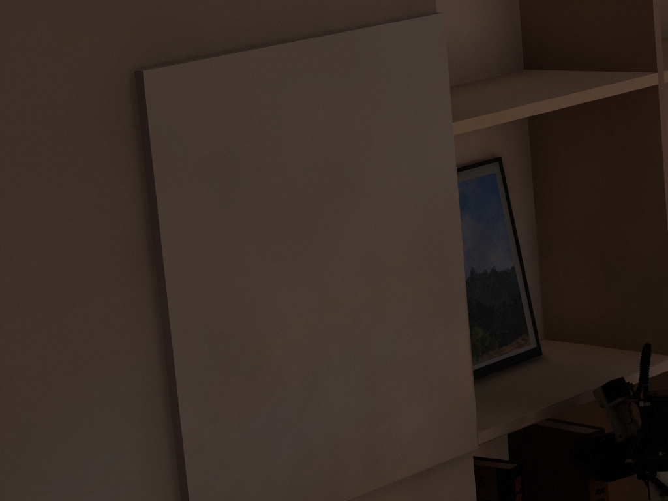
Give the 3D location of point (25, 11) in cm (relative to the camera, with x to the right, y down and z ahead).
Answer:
(-35.8, -27.7, 263.1)

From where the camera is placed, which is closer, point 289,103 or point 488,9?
point 289,103

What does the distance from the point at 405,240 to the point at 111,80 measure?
552 mm

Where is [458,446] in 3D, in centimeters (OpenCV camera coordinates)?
(17.6, 27.7, 320.5)

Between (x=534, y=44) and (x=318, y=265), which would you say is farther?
(x=534, y=44)

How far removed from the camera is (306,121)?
2.945m

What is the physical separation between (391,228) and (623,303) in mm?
715

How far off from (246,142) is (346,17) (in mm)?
250

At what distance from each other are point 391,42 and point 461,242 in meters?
0.316

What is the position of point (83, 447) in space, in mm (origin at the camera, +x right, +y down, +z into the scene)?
(-302, 238, 2741)

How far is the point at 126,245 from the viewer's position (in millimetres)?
2765

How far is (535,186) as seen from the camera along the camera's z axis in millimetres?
3743

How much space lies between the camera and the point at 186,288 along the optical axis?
9.246 feet

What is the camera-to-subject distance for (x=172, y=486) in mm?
2847

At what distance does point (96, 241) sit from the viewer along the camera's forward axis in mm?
2731

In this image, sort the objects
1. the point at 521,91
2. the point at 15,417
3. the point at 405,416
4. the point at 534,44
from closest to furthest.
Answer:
1. the point at 15,417
2. the point at 405,416
3. the point at 521,91
4. the point at 534,44

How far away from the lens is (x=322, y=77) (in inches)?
116.53

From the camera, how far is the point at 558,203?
12.194 ft

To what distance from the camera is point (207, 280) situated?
9.325 feet

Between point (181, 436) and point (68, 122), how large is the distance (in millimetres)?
427

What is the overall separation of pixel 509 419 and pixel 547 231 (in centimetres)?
50.3

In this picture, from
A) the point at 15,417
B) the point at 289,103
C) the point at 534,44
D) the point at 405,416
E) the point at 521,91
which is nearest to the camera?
the point at 15,417

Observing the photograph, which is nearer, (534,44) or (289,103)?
(289,103)
